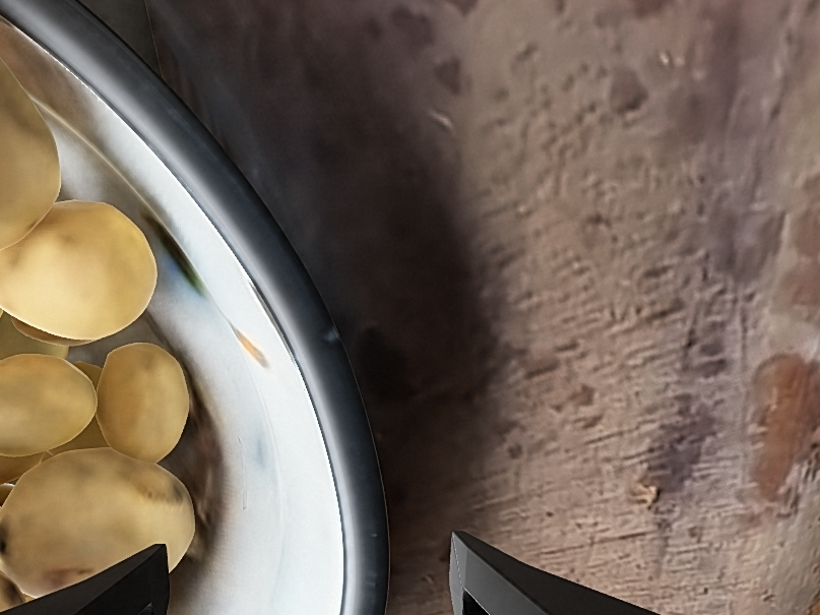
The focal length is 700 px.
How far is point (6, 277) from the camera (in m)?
0.226
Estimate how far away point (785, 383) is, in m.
0.244
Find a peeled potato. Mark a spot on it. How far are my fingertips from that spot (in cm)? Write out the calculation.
Where the fingertips would meet: at (309, 561), depth ≈ 16.3 cm
Peeled potato: at (81, 256), depth ≈ 21.9 cm
Ahead = object depth − fingertip depth = 21.9 − 16.3 = 5.6 cm
Right of the fingertips ≈ -7.3 cm
Down from the fingertips ≈ -7.8 cm
Distance = √(ahead² + right² + down²) = √(5.6² + (-7.3)² + (-7.8)²) = 12.1 cm
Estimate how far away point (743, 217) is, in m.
0.222
